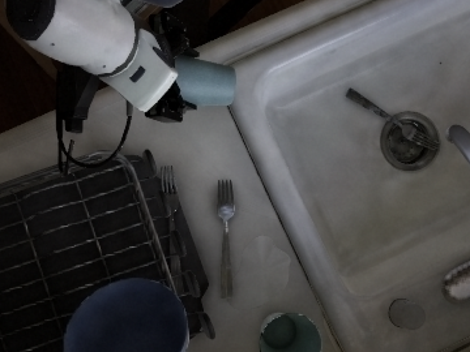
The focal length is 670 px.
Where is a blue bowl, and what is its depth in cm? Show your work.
Position in the image: (112, 330)
Edge pixels: (63, 338), (188, 338)
Size in the image = 188 - 63 = 125 px
Real size ≈ 17.2 cm
Distance from the camera = focal length * real size / size in the image = 670 * 17.2 / 125 = 92.2 cm
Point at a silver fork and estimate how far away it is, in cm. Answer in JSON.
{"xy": [172, 204], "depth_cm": 104.1}
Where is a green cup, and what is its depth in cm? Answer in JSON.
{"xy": [285, 331], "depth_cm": 106.2}
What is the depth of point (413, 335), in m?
1.071
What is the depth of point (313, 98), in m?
1.274
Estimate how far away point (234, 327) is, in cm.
106.1
